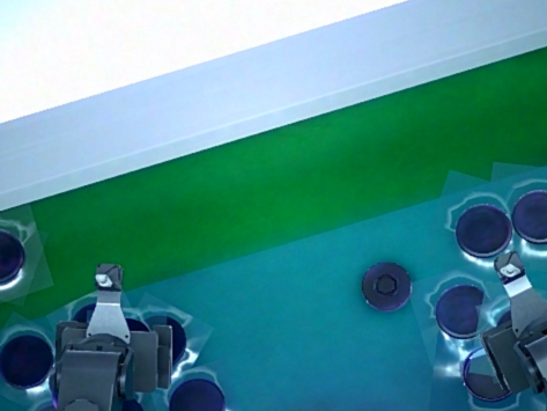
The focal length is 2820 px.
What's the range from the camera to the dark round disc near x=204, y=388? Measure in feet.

roughly 10.2 ft

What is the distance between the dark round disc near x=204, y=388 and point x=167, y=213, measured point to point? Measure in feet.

roughly 0.7 ft

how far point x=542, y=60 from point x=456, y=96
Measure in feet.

roughly 0.4 ft

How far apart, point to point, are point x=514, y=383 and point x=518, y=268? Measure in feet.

roughly 0.4 ft

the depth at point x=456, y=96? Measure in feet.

roughly 10.5 ft

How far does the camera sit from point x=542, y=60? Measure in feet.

roughly 10.5 ft

